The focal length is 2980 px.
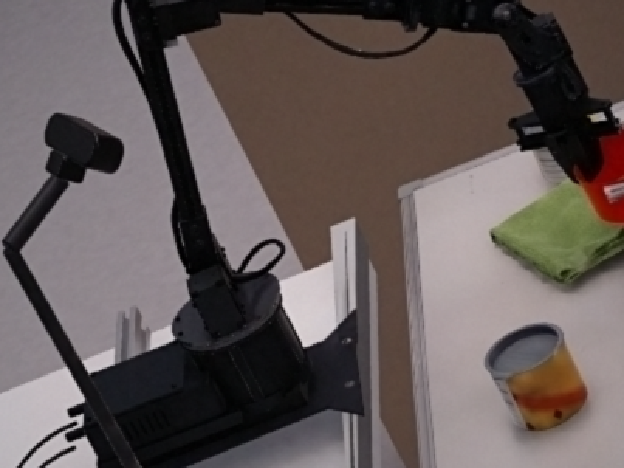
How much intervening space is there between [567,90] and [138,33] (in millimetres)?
357

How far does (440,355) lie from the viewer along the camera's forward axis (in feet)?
8.300

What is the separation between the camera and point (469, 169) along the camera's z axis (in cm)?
278.8

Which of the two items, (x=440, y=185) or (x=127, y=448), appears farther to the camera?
(x=440, y=185)

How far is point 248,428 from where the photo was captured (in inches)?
99.76

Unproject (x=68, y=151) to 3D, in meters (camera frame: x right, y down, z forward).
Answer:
(-0.185, -0.063, 2.269)

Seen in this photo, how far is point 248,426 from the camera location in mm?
2533

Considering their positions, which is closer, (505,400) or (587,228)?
(505,400)

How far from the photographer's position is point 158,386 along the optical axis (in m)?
2.532

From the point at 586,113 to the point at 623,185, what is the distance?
0.228 feet

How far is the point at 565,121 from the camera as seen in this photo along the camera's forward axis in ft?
8.105

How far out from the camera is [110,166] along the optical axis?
88.42 inches

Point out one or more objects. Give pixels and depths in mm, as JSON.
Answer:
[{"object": "grey topped can", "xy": [556, 388], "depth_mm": 2352}]

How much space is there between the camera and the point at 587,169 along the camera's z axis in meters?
2.483

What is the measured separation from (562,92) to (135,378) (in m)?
0.443

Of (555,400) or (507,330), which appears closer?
(555,400)

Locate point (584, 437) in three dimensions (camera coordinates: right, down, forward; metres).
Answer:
(0.213, 0.159, 2.334)

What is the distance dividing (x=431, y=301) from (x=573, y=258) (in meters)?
0.144
